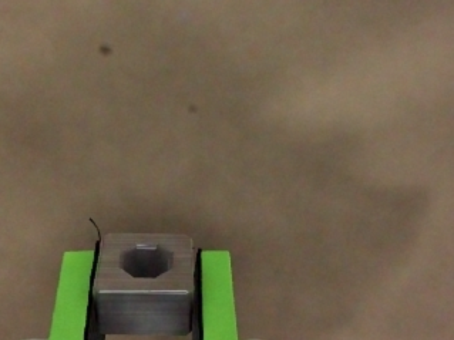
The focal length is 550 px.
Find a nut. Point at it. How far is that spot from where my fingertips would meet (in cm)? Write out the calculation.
Where the fingertips would meet: pixel (147, 274), depth ≈ 14.1 cm
Nut: pixel (127, 300), depth ≈ 11.8 cm
Ahead = object depth − fingertip depth = 11.8 − 14.1 = -2.3 cm
Right of the fingertips ≈ -0.3 cm
Down from the fingertips ≈ 0.4 cm
Straight-line distance = √(ahead² + right² + down²) = √((-2.3)² + (-0.3)² + 0.4²) = 2.4 cm
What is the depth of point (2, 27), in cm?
12.9
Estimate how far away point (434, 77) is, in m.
0.137
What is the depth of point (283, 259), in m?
0.171
